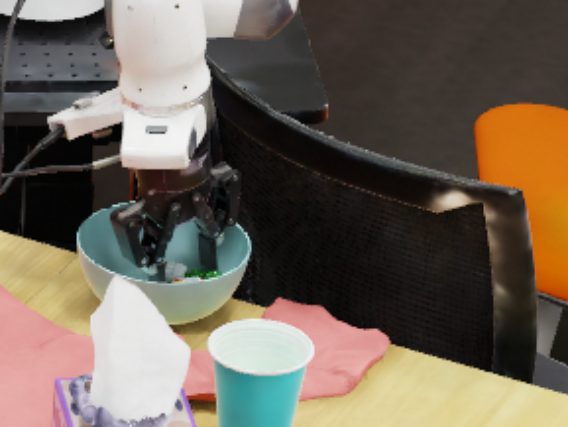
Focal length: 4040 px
Operator: Checking: how far is the teal cup near [278, 359] from my camera right now? Round it. Write numbers in words.
Robot: Three hundred seventy-three centimetres.
Operator: Judge whether pixel [496, 276] lies more than 200 centimetres away from the camera. Return a boolean.
Robot: True
Operator: How far into the scene is pixel [356, 256], counting from the camera? Round it. Write numbers in words.
Robot: Four hundred six centimetres.
Operator: For this image, determine the depth of pixel [87, 150]. Round it. Write numbers in words.
Robot: Four hundred thirty-three centimetres.
